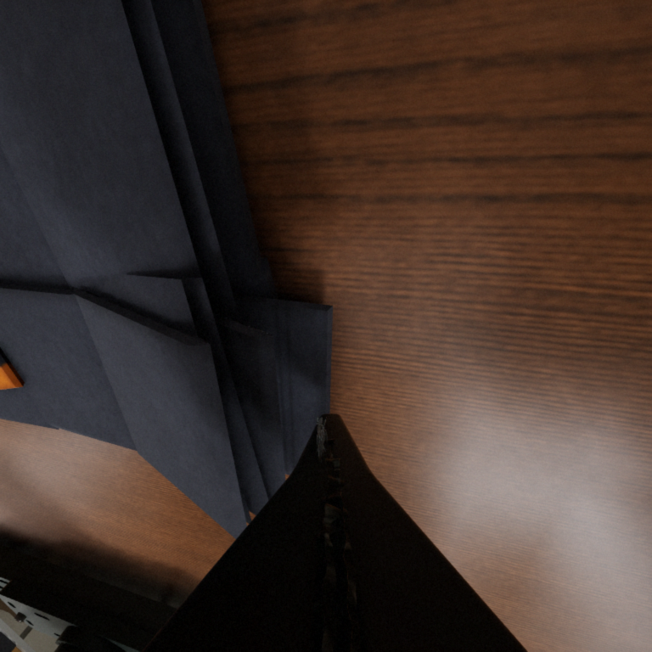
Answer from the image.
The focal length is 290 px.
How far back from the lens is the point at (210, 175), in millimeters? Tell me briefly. 89 mm, roughly.
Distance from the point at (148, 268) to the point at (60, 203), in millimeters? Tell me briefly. Approximately 39 mm.
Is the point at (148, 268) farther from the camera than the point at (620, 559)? no
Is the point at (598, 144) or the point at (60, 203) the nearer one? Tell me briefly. The point at (598, 144) is closest.
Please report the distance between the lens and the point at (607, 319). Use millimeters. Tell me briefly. The camera is 85 mm from the point at (607, 319).
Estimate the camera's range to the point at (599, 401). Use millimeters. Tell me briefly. About 96 mm from the camera.
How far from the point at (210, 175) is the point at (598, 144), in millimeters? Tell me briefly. It comes to 101 mm.
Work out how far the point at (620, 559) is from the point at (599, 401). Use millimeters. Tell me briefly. Best guess: 86 mm.
